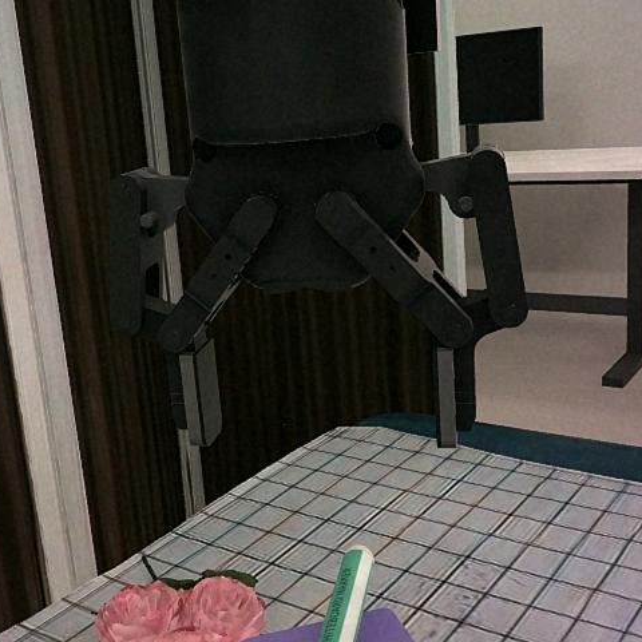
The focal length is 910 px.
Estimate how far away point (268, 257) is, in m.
0.318
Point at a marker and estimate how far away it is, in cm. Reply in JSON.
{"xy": [347, 583], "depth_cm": 39.1}
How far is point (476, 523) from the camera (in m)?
0.889
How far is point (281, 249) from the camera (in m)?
0.316
